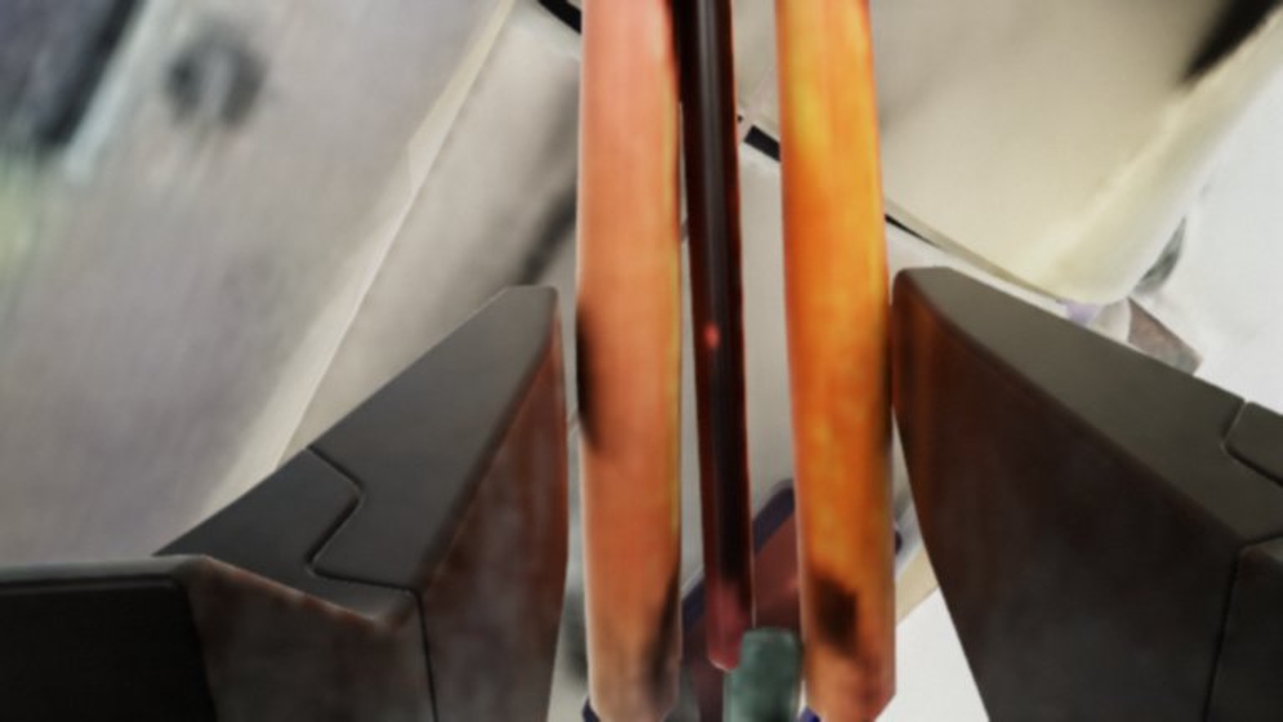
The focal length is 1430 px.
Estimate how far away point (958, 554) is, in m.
0.097
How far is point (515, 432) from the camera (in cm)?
8.3
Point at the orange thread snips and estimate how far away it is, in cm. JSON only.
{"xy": [633, 298], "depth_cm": 10.4}
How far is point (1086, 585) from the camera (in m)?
0.078
